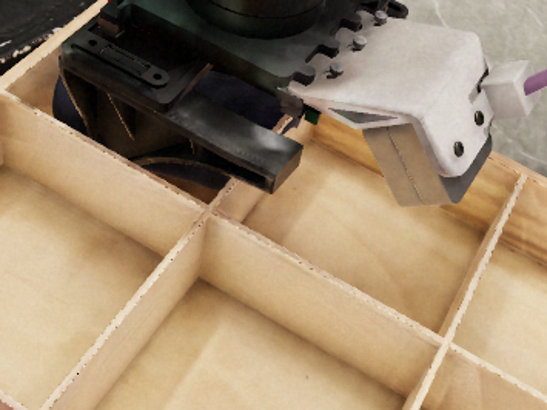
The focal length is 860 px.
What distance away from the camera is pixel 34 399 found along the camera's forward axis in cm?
34.0

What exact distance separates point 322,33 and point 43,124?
5.10 inches

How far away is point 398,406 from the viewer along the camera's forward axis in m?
0.367

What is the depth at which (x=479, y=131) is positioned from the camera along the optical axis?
1.047ft

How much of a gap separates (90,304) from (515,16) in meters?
0.357

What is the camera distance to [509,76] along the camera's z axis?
318 millimetres

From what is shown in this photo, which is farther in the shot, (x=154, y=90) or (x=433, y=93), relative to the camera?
(x=154, y=90)

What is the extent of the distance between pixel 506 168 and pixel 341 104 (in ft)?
0.438

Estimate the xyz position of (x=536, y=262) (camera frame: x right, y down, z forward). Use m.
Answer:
(0.133, 0.029, 0.432)

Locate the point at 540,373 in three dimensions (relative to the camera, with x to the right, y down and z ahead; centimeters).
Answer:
(12.1, 7.7, 39.0)

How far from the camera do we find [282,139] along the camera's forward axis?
32.4 centimetres

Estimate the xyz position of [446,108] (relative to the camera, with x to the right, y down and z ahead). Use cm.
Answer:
(6.1, -3.4, 30.3)

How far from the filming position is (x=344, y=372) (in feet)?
1.222

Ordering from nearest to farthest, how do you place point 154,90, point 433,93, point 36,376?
point 433,93 < point 154,90 < point 36,376

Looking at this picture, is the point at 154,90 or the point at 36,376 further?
the point at 36,376

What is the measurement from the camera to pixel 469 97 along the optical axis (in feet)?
1.056

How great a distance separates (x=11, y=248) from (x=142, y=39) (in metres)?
0.114

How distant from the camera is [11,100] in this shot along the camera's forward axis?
0.373 meters

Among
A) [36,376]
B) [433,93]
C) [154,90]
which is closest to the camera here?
[433,93]

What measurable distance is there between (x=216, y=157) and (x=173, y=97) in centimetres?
3.0

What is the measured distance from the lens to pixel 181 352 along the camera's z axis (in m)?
0.364

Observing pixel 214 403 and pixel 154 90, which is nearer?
pixel 154 90

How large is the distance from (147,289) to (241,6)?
11.1cm
